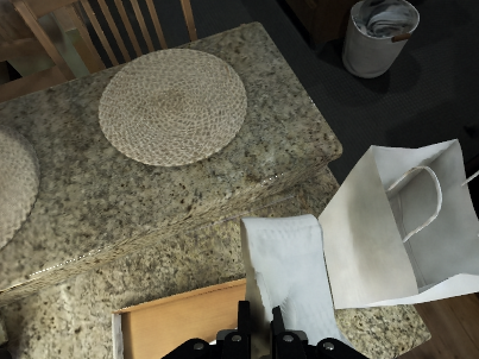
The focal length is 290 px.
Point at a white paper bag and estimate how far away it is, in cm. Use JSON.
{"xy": [405, 225], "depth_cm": 60.6}
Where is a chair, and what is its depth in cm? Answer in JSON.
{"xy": [43, 8], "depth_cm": 79.9}
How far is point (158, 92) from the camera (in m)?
0.760
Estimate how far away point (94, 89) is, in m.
0.768
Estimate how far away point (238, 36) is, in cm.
83.7
